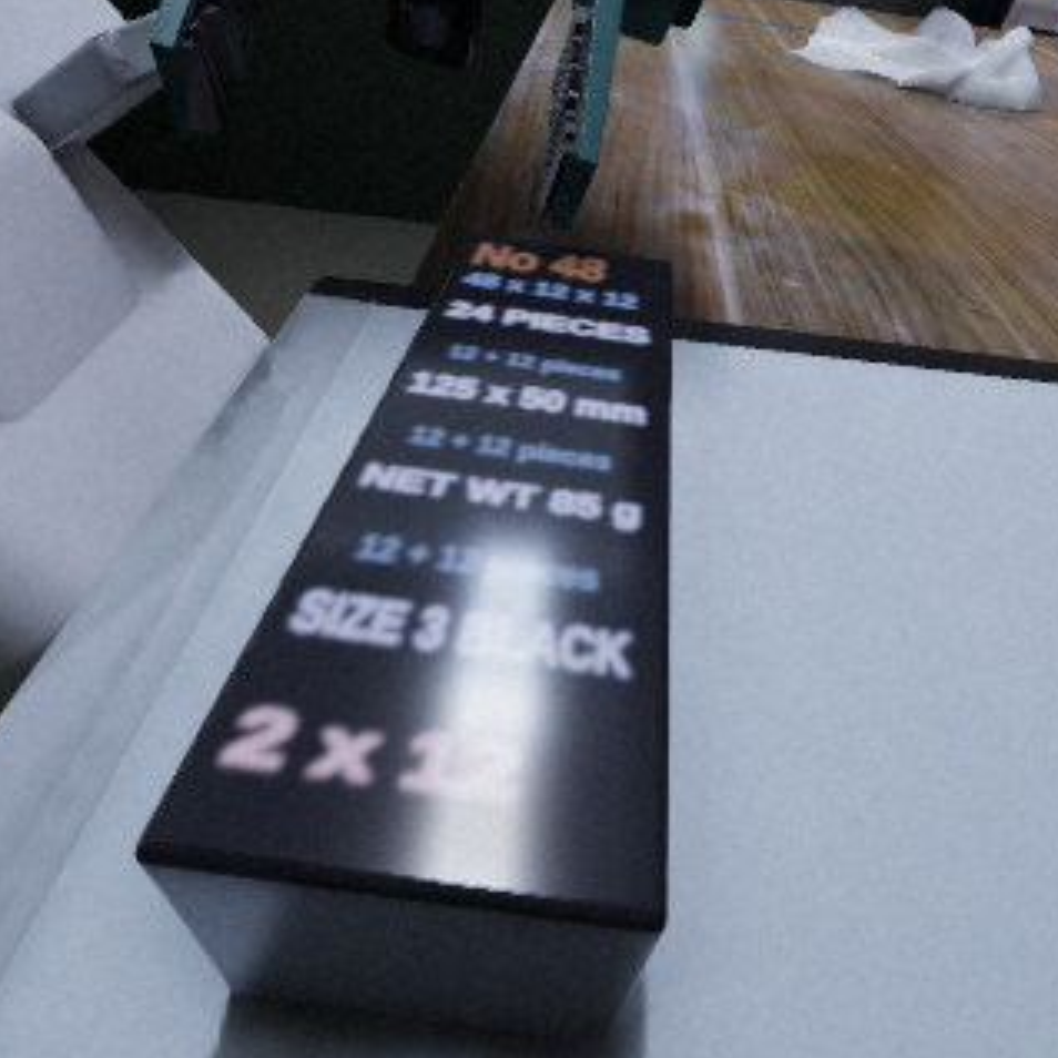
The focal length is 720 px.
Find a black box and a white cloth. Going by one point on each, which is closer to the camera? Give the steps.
Black box: pixel (347, 783), depth: about 6.6 cm
White cloth: pixel (1016, 88), depth: about 54.7 cm
Compare the depths: 6.6 < 54.7
Closer: black box
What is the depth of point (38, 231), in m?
0.40
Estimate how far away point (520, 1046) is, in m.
0.08
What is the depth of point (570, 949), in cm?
6.5
